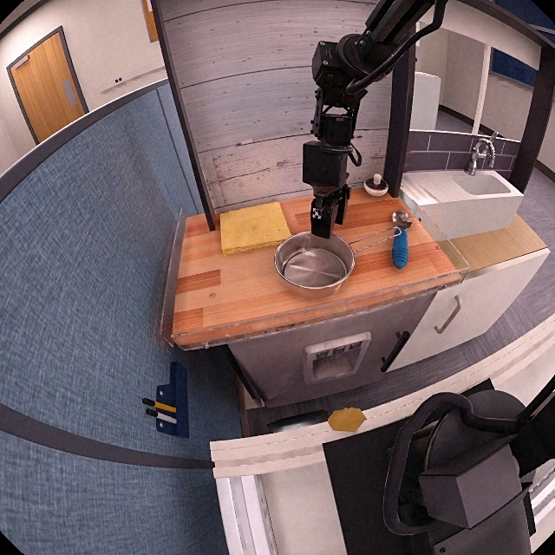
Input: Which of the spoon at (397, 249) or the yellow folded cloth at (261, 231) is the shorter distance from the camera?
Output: the spoon
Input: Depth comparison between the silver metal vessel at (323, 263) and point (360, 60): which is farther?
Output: the silver metal vessel at (323, 263)
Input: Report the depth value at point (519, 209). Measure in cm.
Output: 119.3 centimeters
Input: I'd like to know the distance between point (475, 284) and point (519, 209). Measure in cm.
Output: 157.4 centimeters
